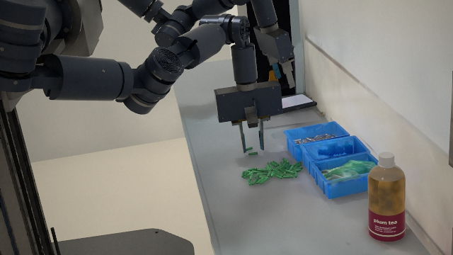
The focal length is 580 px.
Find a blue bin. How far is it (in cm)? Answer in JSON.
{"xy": [316, 129], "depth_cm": 151.1}
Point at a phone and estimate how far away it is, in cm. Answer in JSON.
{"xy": [306, 100], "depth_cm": 176.1}
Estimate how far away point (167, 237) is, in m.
1.821
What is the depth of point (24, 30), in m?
0.923
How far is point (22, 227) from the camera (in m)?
1.464
